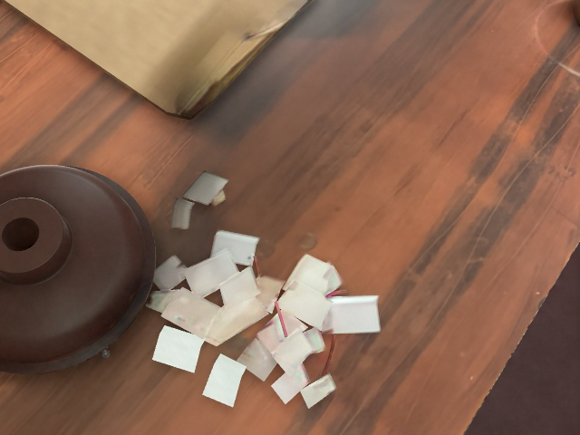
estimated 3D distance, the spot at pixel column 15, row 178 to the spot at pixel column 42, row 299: 0.09 m
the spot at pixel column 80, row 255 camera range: 0.39 m
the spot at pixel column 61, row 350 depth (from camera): 0.38 m
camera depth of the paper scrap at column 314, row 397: 0.40 m
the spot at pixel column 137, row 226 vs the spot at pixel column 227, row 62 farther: The spot at pixel column 227, row 62
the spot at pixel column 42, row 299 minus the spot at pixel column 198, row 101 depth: -0.10 m
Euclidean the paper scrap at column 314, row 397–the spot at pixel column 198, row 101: 0.23 m
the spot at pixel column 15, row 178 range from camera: 0.41 m
